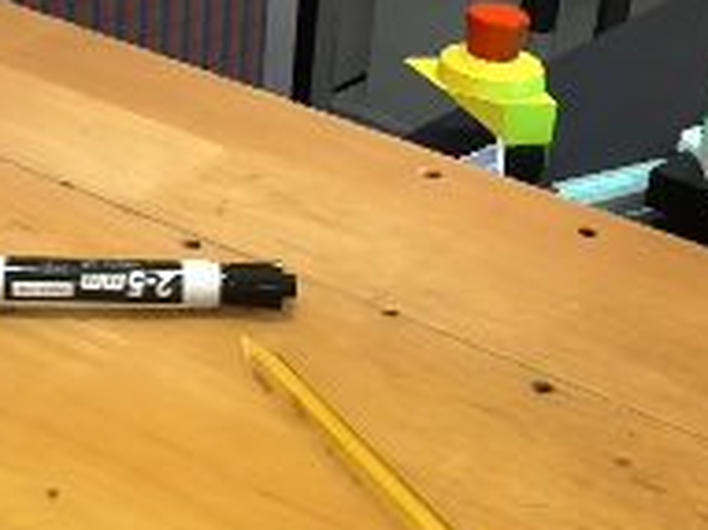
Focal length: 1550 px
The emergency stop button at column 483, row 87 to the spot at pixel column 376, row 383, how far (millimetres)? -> 451 mm
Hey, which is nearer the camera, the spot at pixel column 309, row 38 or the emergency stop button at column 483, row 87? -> the emergency stop button at column 483, row 87
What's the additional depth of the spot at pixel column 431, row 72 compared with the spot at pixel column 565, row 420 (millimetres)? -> 461 mm
